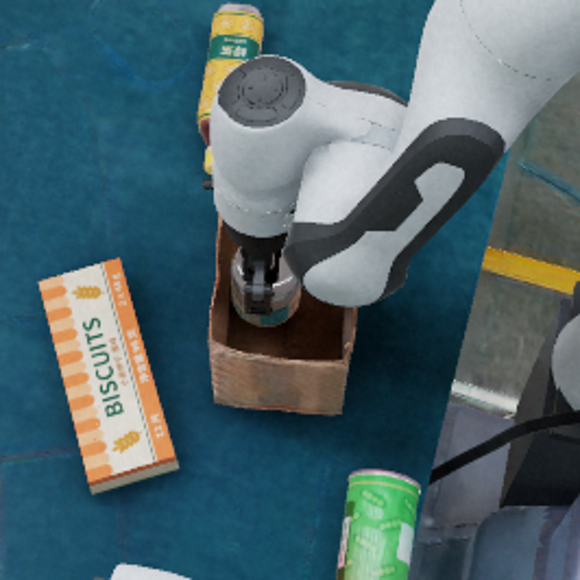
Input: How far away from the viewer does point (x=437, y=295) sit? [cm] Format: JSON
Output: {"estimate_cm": 151}
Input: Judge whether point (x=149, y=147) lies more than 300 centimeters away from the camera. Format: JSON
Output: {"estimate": false}
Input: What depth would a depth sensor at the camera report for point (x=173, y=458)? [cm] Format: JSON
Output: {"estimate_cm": 140}
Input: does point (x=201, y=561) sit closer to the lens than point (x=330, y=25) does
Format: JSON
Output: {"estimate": true}
